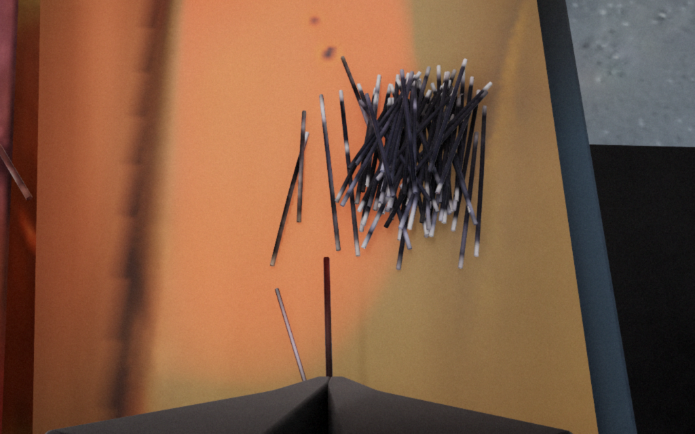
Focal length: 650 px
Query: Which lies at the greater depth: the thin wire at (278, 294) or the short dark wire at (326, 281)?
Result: the thin wire
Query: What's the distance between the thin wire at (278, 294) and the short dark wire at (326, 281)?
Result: 4.2 cm
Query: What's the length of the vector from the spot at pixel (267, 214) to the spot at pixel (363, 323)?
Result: 4.3 cm
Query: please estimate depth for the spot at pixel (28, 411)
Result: 13.6 cm
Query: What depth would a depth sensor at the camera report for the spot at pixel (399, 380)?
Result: 16.7 cm
